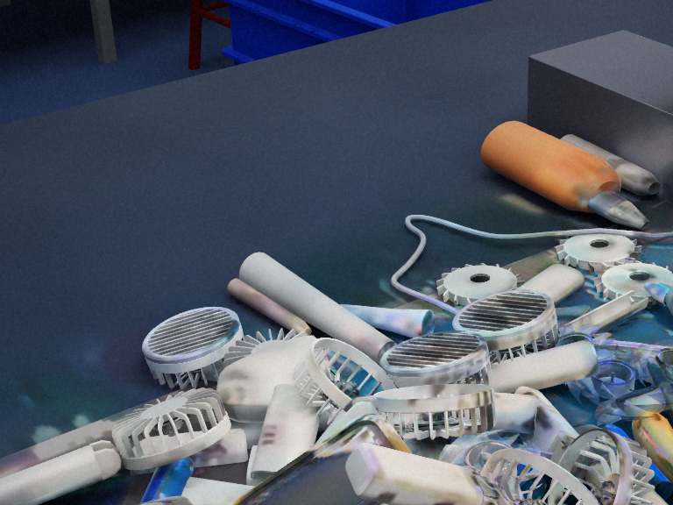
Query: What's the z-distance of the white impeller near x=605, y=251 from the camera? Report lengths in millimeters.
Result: 879 mm
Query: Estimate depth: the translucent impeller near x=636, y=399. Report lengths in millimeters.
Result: 698 mm
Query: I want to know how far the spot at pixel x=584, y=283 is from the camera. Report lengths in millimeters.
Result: 855 mm
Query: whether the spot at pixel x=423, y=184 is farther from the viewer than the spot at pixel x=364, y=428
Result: Yep
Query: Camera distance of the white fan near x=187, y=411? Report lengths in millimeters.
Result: 677 mm
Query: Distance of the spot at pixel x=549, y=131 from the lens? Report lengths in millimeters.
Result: 1065 mm
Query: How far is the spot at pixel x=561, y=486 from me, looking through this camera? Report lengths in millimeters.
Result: 653 mm
